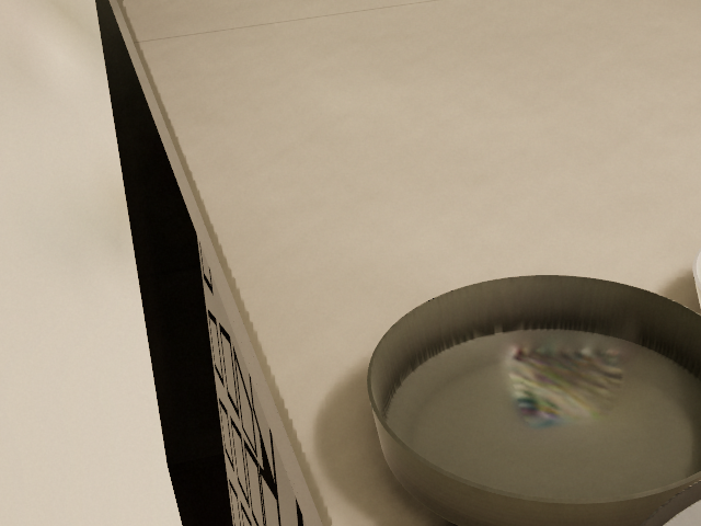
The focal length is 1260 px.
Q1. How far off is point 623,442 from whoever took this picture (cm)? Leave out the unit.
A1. 67.6

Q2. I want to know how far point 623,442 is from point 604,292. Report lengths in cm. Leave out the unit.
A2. 10.0

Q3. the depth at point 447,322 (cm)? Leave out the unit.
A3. 73.7

